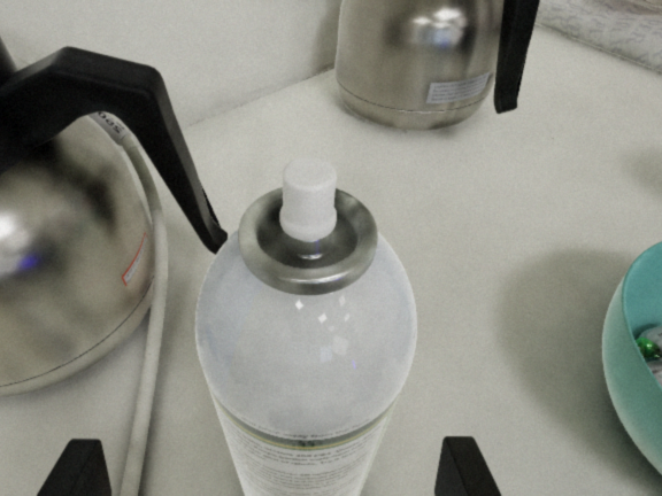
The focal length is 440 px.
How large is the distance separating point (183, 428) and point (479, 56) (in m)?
0.386

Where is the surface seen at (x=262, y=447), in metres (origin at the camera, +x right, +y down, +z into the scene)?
(-0.020, 0.057, 0.124)

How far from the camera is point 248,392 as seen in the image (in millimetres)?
104

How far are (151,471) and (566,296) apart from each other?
0.290 m

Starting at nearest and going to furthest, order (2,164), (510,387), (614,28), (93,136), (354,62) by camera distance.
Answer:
1. (2,164)
2. (93,136)
3. (510,387)
4. (354,62)
5. (614,28)

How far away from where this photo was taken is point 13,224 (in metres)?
0.187

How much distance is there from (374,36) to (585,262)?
25.7cm

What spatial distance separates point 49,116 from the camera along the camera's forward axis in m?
0.189

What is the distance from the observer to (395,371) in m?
0.111

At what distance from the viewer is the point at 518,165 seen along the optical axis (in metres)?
0.428

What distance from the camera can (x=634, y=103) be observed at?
517 mm

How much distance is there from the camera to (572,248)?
0.358m

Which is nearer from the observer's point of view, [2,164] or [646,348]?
[2,164]

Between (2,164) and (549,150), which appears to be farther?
(549,150)

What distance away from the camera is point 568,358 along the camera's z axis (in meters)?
0.291

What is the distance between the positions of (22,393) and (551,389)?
312 millimetres

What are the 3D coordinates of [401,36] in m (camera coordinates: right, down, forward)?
(0.060, -0.184, 0.388)
